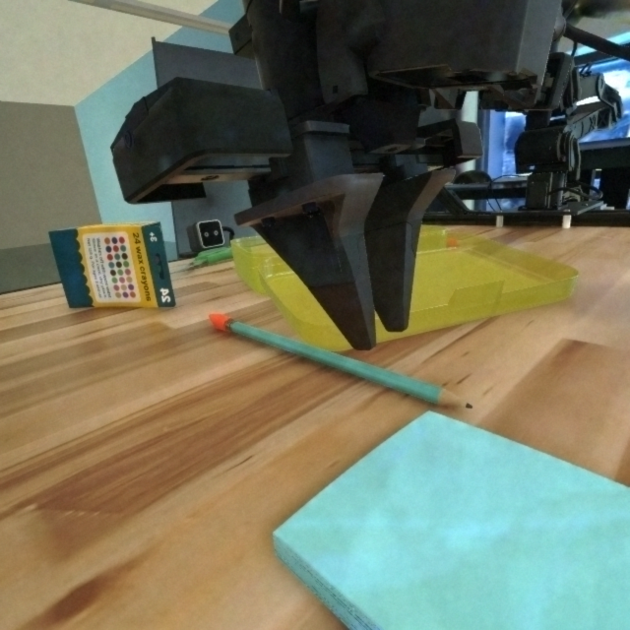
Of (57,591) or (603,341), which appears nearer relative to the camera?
(57,591)

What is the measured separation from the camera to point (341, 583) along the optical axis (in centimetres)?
8.7

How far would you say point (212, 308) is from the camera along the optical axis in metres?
0.342

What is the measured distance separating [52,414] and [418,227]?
0.643 feet

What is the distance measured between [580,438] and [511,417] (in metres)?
0.023

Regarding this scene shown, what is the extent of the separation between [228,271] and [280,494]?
40.5cm

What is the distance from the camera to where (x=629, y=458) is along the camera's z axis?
0.428ft

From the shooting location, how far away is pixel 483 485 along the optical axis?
10.8 cm

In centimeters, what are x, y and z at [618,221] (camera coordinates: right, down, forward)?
(46.8, -14.3, 60.5)

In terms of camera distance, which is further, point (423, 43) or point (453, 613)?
point (423, 43)

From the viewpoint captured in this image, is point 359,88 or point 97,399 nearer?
point 359,88

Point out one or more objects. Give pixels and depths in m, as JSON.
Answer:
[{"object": "green scissors", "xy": [211, 256], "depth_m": 0.566}, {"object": "teal pencil", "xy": [381, 377], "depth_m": 0.185}]

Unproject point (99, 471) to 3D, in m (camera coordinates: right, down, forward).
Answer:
(-0.079, 0.058, 0.145)

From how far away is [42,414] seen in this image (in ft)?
0.617

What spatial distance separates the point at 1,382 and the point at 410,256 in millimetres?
240

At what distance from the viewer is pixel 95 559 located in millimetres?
109

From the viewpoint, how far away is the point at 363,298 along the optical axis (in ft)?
0.534

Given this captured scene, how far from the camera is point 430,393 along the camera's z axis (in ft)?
0.550
